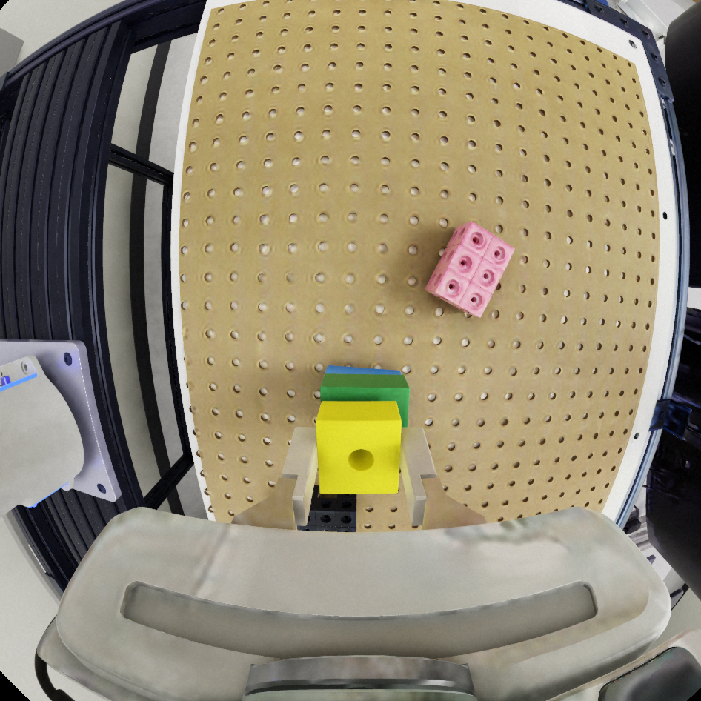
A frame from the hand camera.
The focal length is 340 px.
What distance is the spot at (410,507) from the camera at? Use cm. Answer in a sentence.
The spot at (410,507) appears at a camera distance of 14.9 cm.

The pink block at pixel (484,253) — depth? Use cm. Answer in a sentence.
In this image, the depth of the pink block at pixel (484,253) is roughly 22.5 cm.

I'd like to know how much farther the spot at (168,212) is than the yellow block at pixel (374,454) from where the camera is. Use cm. Answer in a sentence.
The distance from the camera to the spot at (168,212) minus the distance to the yellow block at pixel (374,454) comes out to 86.0 cm.

The spot at (447,148) is how far from the camera? Use cm. Tell me briefly.
The spot at (447,148) is at a depth of 24.3 cm.

Depth estimate for the spot at (184,557), please. Use cm. Answer in a sentence.
The distance between the camera and the spot at (184,557) comes out to 8.8 cm.

